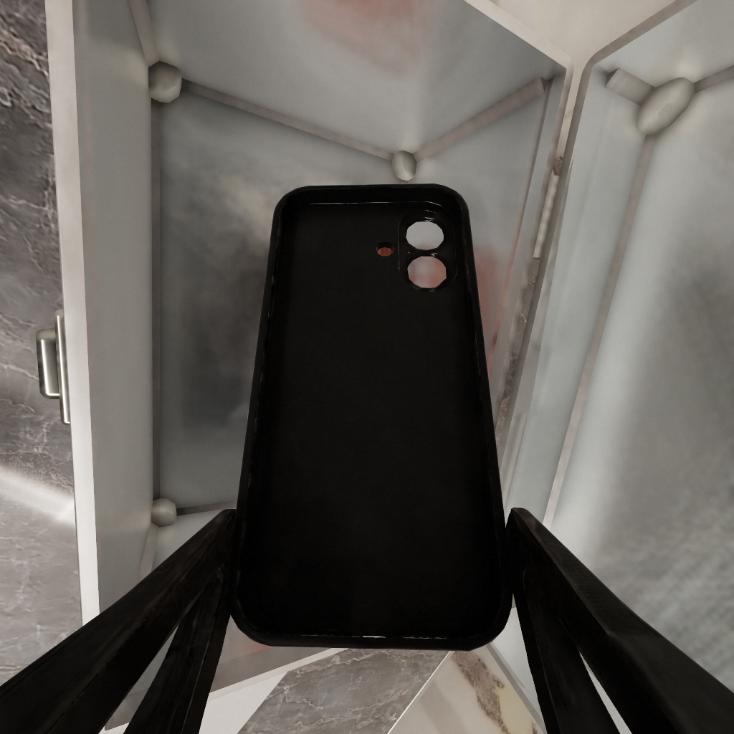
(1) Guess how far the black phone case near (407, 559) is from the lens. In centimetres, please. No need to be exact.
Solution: It's roughly 10 cm from the lens.
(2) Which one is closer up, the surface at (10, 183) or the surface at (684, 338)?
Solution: Closer: the surface at (684, 338)
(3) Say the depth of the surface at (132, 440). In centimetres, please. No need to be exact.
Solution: Depth: 14 cm.
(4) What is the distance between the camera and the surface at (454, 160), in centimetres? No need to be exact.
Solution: 18 cm or so.
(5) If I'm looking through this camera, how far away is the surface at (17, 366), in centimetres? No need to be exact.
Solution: 17 cm or so.
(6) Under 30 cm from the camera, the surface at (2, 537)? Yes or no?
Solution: yes
